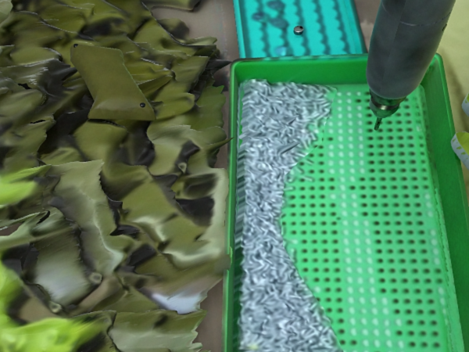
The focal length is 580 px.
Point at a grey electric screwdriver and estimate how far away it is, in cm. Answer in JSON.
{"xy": [388, 77], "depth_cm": 30.4}
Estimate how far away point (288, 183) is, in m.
0.42
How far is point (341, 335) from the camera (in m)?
0.37
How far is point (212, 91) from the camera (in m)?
0.45
